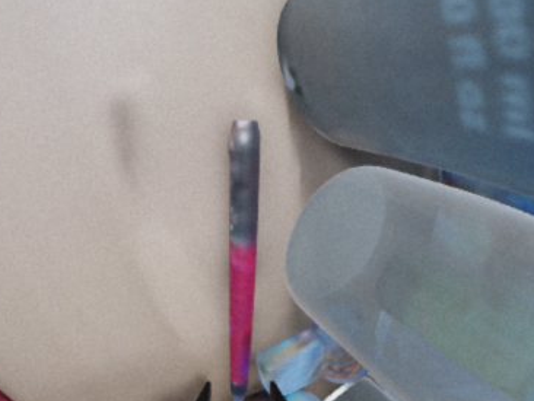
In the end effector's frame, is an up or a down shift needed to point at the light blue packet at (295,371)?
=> You'd move down.
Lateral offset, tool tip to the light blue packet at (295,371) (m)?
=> From here, 0.030 m to the right.
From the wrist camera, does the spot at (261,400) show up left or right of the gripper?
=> right
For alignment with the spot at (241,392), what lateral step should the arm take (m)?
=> About 0.001 m to the right.
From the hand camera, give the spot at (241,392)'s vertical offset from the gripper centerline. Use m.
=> 0.022 m down relative to the gripper axis.
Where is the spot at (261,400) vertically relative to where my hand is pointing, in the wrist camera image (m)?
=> Moving 0.041 m down aligns it.
